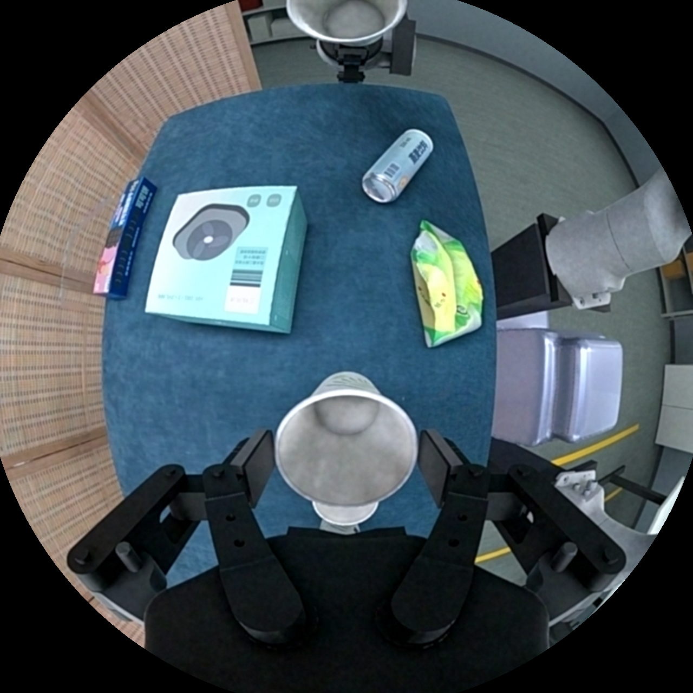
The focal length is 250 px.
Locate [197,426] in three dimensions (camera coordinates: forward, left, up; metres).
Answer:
(0.318, 0.223, -0.120)

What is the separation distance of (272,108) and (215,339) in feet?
1.586

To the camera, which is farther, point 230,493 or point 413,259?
point 413,259

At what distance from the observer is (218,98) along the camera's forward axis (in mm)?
427

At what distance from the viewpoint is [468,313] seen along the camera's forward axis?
0.300m

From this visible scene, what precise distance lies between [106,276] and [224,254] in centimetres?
28.1

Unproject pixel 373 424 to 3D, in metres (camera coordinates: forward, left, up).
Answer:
(0.188, -0.021, -0.061)

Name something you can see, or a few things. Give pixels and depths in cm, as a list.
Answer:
- paper cup (378, 452): 15.5 cm
- teal green product box (241, 256): 23.1 cm
- light blue drink can (402, 167): 28.0 cm

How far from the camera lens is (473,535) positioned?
0.040 meters

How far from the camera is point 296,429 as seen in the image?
14.3 centimetres

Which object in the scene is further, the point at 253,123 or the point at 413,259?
the point at 253,123

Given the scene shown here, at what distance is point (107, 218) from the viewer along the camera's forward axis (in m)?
0.474

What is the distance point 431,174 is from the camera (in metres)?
0.334

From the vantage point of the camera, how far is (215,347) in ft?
1.055

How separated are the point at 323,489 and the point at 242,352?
0.801 feet

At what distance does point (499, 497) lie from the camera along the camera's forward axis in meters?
0.064

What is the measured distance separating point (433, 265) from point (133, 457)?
58.6 centimetres
